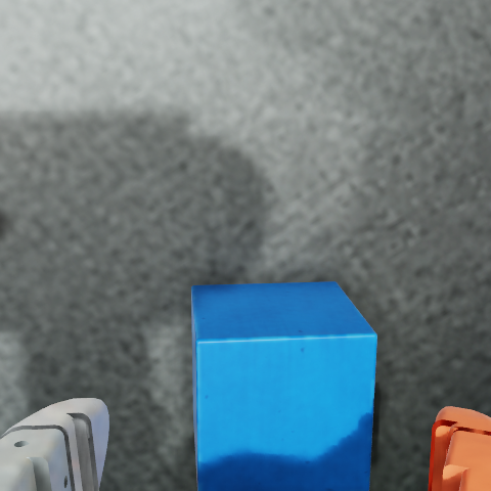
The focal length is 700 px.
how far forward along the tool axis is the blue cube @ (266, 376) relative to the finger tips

15 millimetres

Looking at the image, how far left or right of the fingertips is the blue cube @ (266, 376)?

9 millimetres to the right

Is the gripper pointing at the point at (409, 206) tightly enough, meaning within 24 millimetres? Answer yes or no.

No

